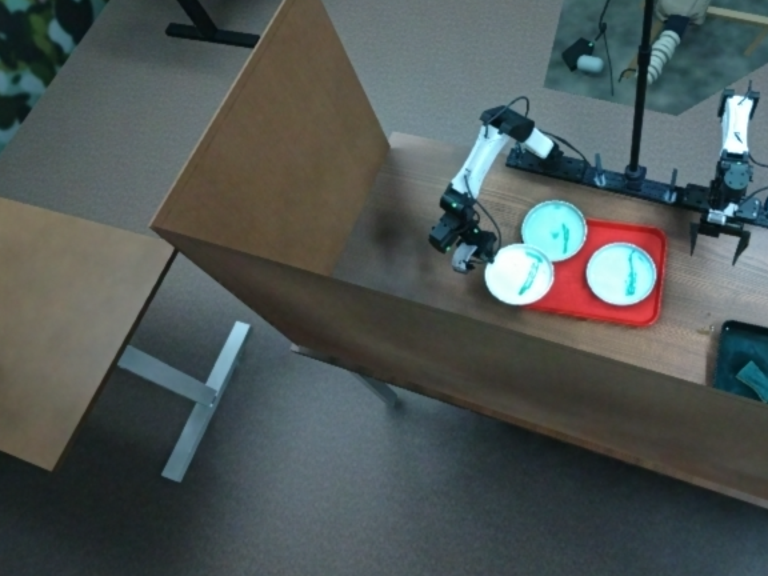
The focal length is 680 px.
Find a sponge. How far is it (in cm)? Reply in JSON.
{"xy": [759, 382], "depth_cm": 167.1}
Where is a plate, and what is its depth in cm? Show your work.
Location: (632, 268)
Endpoints: (598, 250), (644, 297)
Size in pixels = √((644 - 598)² + (297 - 250)²) = 66 px
Actual size ≈ 18.2 cm
Distance = focal length · actual size / size in pixels = 680 · 18.2 / 66 = 187.5 cm
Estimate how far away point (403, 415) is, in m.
2.578
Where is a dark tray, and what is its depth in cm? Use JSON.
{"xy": [735, 346], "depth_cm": 173.9}
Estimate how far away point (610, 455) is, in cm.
168.1
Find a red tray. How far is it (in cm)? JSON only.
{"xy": [563, 288], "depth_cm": 190.3}
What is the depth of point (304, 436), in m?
2.610
